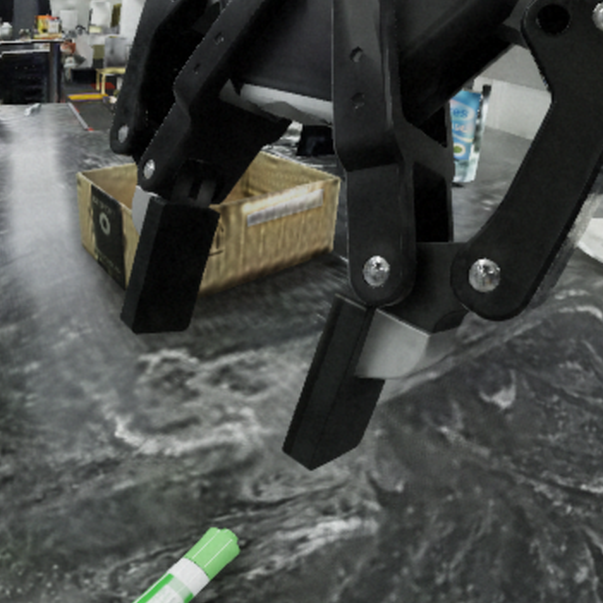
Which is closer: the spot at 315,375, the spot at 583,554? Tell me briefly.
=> Looks like the spot at 315,375.
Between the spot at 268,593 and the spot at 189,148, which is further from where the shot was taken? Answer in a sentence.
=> It's the spot at 268,593.
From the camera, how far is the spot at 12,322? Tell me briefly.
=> Maybe 37.3 centimetres.
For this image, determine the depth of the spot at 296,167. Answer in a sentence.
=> That's 54.7 centimetres.
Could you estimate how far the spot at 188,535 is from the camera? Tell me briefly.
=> Around 23.9 centimetres.
